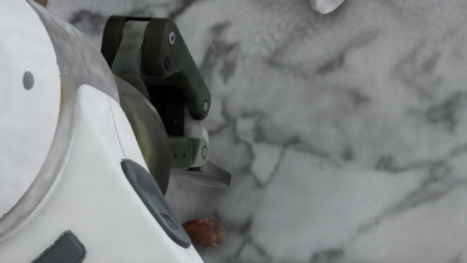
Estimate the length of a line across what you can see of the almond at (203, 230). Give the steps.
Physical size ≈ 1.3 cm
Edges: (203, 218), (203, 247)
Apparent size = 247 - 218 = 29 px
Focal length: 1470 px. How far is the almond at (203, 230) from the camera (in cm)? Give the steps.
Depth = focal length · physical size / apparent size = 1470 · 1.3 / 29 = 65.9 cm
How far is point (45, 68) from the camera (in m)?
0.420
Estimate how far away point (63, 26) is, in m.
0.451
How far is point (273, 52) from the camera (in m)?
0.664
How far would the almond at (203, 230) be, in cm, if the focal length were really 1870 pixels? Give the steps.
Depth = focal length · physical size / apparent size = 1870 · 1.3 / 29 = 83.8 cm
